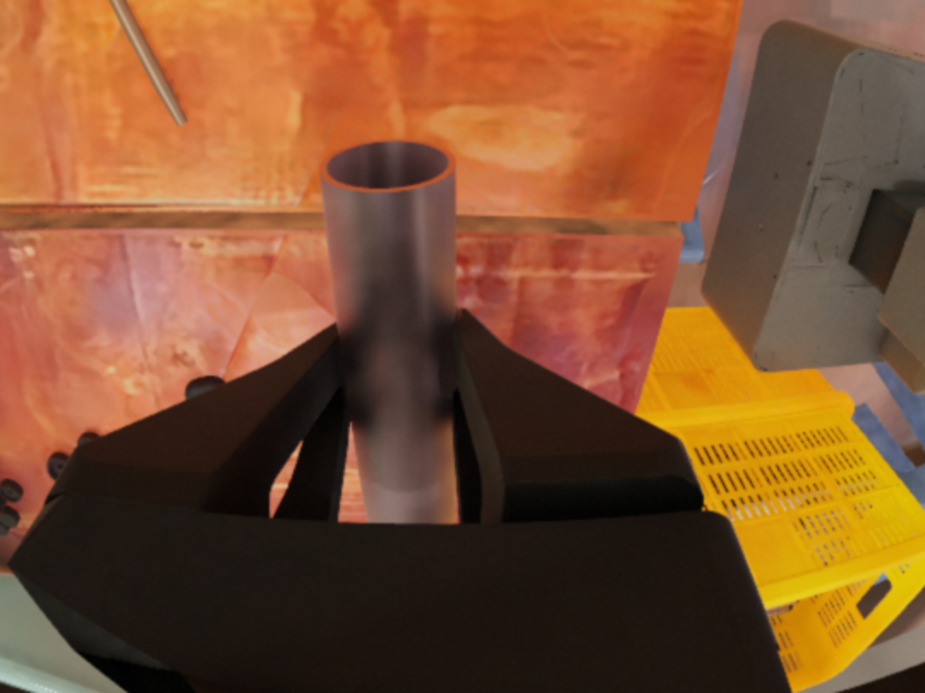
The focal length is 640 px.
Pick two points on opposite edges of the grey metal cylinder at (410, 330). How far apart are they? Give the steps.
Real size ~ 2.1 cm
Edges: (338, 333), (452, 329)
Size in pixels = sqrt((452 - 338)**2 + (333 - 329)**2) = 114 px
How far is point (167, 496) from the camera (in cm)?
5.4
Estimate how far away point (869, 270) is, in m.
0.749
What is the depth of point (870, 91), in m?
0.665
